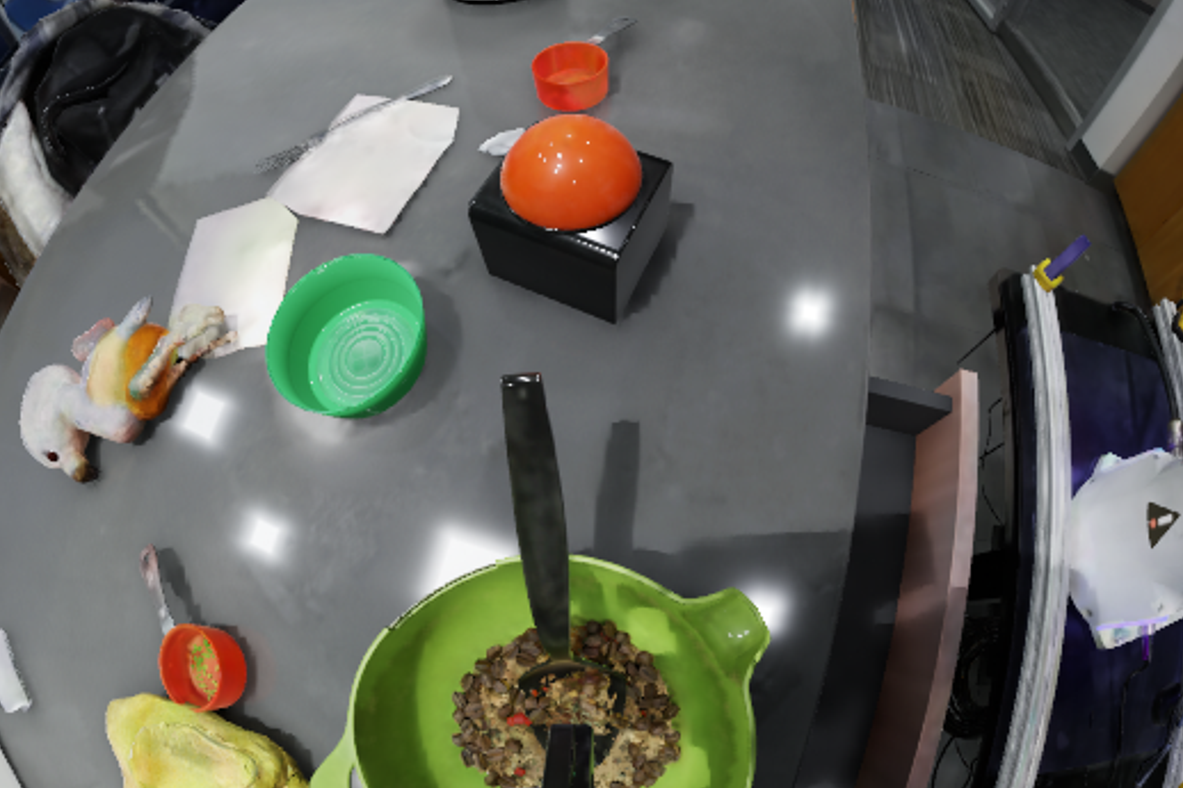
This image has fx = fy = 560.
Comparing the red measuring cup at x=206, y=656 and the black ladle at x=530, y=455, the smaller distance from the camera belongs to the black ladle.
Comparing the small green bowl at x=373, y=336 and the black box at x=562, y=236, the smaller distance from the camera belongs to the black box.
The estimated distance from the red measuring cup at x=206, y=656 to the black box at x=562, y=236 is 38.3 cm.
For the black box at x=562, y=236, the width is 12.3 cm.
